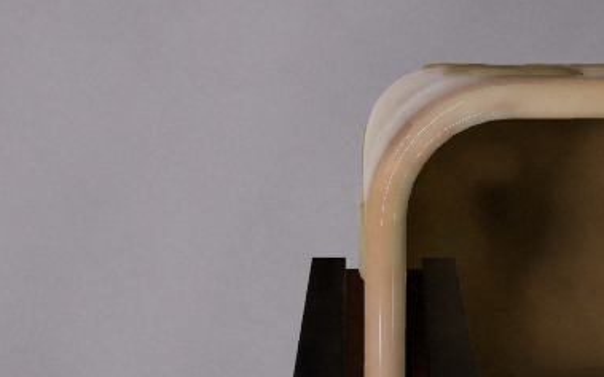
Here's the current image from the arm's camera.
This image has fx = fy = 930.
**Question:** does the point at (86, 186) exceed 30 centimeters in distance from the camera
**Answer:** yes

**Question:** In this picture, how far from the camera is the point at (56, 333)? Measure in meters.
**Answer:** 0.602 meters

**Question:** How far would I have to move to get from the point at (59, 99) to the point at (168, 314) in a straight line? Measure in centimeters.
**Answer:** 14.9 centimeters

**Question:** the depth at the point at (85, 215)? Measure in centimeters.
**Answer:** 58.8 centimeters

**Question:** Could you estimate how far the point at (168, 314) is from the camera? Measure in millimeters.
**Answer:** 595 millimeters

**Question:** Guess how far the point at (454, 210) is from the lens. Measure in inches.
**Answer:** 8.2 inches

